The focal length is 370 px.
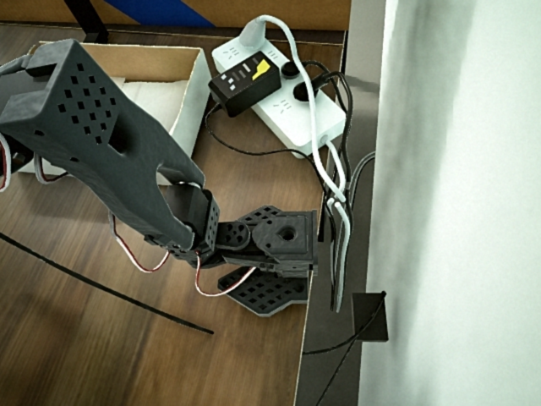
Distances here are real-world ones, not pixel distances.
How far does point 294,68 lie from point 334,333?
32.43 inches

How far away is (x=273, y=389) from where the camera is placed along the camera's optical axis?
0.339m

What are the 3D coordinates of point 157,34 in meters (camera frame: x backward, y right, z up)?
(-0.587, -0.178, 0.267)

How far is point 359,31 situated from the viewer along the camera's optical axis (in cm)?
160.5

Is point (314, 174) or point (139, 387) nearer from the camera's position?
point (139, 387)

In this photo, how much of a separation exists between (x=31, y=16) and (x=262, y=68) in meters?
0.451

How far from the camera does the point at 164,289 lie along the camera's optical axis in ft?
1.294

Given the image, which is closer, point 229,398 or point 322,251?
point 229,398

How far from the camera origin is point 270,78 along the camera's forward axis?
1.448 feet

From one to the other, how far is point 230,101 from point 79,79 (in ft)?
0.879

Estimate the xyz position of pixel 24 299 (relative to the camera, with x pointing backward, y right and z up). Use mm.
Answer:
(-408, -266, -104)

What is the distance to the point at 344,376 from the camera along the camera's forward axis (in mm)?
1004

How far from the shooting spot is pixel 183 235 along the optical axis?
0.251 meters

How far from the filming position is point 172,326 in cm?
37.6

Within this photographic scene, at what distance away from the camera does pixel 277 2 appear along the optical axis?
52.0cm

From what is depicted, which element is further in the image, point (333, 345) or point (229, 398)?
point (333, 345)

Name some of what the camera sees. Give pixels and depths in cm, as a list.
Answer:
- white plug [248, 41]: 48.5 cm
- adapter [254, 83]: 43.3 cm

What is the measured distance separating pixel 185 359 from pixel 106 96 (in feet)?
0.879
